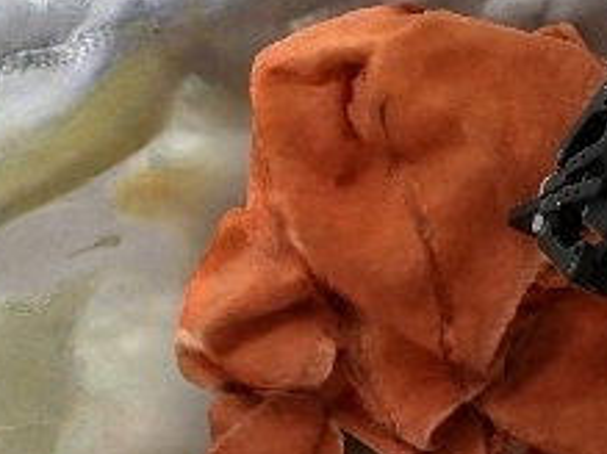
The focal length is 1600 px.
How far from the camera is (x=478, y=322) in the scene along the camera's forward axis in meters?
0.96

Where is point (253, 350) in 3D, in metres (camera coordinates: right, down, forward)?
(-0.030, 0.075, 0.969)

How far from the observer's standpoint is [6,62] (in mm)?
1074

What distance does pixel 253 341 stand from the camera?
973mm

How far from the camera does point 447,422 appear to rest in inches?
37.60

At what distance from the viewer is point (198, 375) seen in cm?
99.7

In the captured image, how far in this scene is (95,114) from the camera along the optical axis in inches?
42.22

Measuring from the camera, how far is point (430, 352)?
3.162 feet

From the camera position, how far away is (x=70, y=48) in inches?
43.08

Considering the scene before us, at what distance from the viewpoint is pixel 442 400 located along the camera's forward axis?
965 mm
